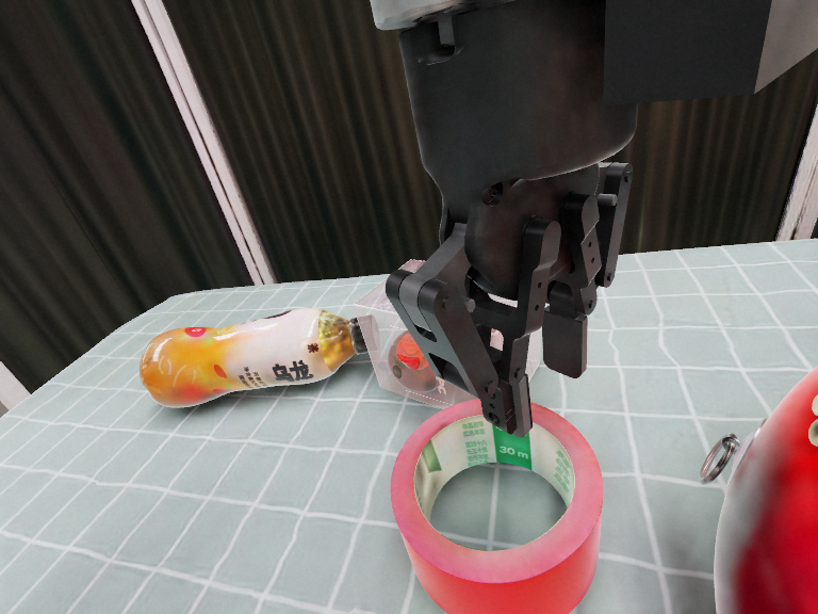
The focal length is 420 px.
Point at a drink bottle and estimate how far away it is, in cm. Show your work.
Location: (271, 352)
Opposite edges: (139, 376), (352, 334)
Size in pixels = √((352 - 139)² + (376 - 334)²) = 217 px
Physical size ≈ 17.8 cm
Distance = focal length × physical size / size in pixels = 420 × 17.8 / 217 = 34.5 cm
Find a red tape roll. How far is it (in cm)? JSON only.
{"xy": [442, 450], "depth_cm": 24.6}
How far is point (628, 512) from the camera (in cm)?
22.1
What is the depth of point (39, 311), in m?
0.69
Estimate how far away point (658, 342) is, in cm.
32.4
